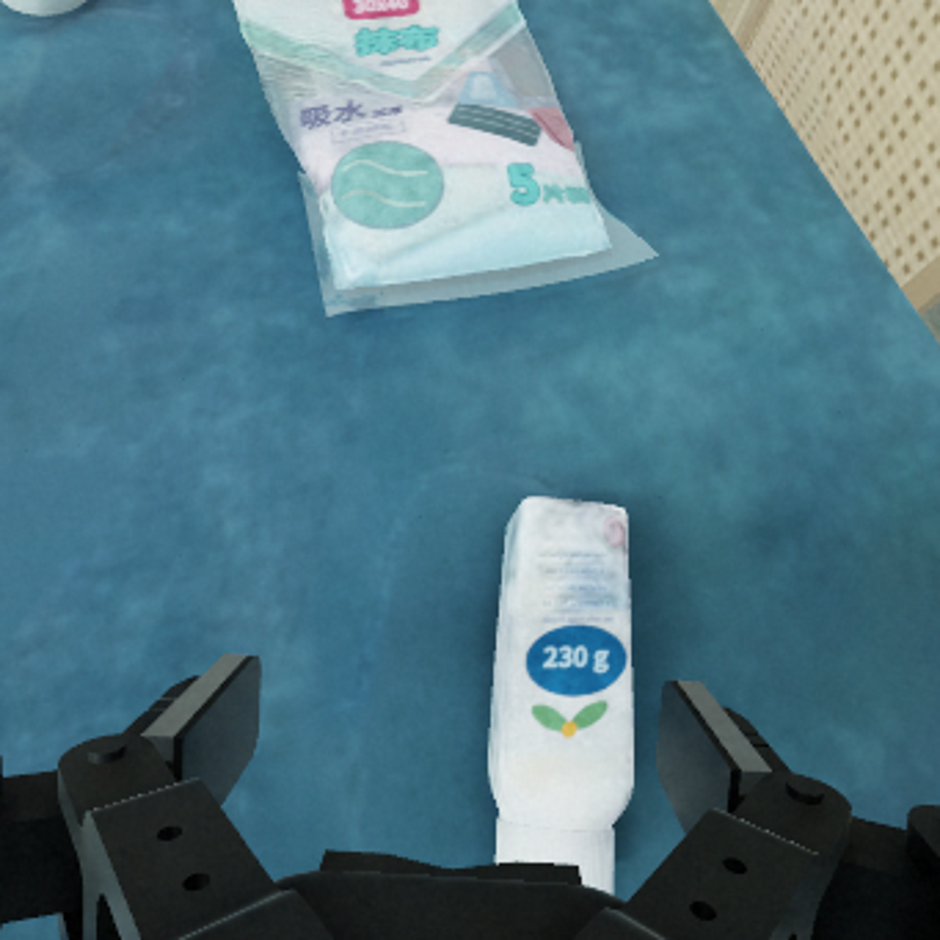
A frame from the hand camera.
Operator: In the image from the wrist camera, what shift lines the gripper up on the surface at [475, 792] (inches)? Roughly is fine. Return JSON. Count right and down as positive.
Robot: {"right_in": 0, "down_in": 3}
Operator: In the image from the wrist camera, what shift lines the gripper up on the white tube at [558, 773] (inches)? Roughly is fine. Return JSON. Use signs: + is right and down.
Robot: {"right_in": 1, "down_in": 2}
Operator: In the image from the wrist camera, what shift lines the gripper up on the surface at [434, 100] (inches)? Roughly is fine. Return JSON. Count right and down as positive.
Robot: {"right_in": -1, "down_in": -9}
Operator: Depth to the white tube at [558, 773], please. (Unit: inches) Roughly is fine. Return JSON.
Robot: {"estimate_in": 9}
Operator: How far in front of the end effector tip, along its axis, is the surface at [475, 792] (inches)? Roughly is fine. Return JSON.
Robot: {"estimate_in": 4}
